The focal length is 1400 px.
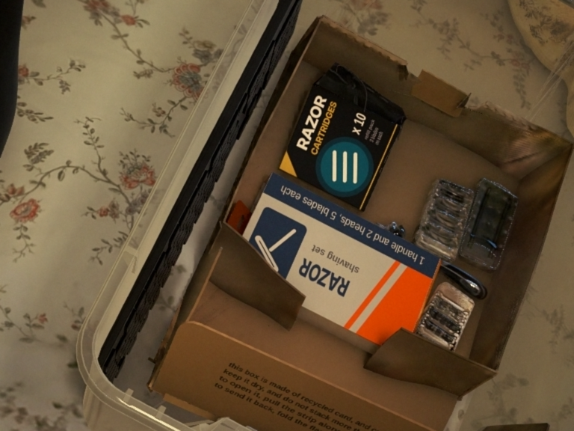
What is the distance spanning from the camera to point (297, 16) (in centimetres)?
138.2

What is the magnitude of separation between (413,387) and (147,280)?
0.310 metres

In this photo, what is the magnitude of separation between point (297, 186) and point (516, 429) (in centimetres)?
32.0

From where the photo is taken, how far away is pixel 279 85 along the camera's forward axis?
1.399 m

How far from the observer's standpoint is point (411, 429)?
0.969 m

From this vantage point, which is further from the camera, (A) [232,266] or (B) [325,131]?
(B) [325,131]

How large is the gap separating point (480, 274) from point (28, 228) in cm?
44.9

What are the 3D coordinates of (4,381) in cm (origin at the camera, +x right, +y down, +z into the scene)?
(-24.9, 14.5, 123.2)

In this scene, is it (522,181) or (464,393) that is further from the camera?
(522,181)

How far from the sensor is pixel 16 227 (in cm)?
127.9

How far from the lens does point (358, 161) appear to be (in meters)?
1.371

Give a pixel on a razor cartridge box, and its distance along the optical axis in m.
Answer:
(365, 126), 1.375 m

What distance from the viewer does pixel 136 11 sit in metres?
1.385

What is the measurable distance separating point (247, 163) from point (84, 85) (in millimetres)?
191

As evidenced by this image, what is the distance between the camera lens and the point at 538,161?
1.418 meters

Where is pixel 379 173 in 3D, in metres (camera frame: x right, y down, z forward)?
(0.090, -0.041, 1.374)

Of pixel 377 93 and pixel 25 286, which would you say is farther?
pixel 377 93

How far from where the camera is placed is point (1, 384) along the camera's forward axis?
4.035 ft
